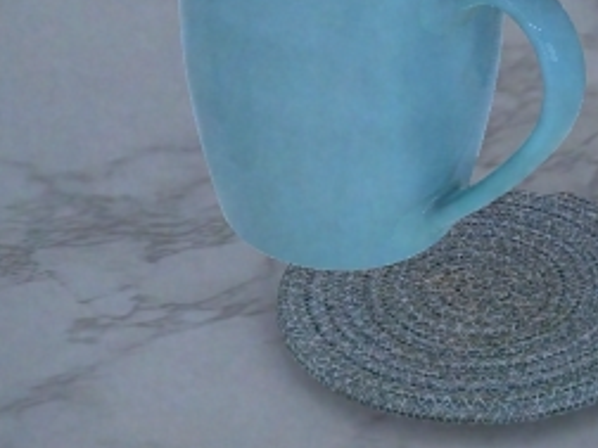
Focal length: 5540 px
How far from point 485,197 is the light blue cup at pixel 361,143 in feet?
0.1 feet
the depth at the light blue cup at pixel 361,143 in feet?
4.4 feet
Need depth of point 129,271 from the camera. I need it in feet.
5.0 feet
